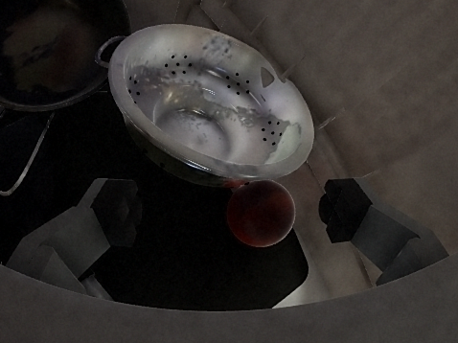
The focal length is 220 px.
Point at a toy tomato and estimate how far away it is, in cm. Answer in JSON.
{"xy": [254, 219], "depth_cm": 10.2}
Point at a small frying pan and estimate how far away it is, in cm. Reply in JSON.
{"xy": [44, 7], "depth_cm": 8.0}
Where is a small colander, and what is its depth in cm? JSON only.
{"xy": [202, 90], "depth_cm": 13.7}
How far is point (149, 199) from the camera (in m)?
0.12
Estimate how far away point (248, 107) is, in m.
0.14
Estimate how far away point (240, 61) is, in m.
0.13
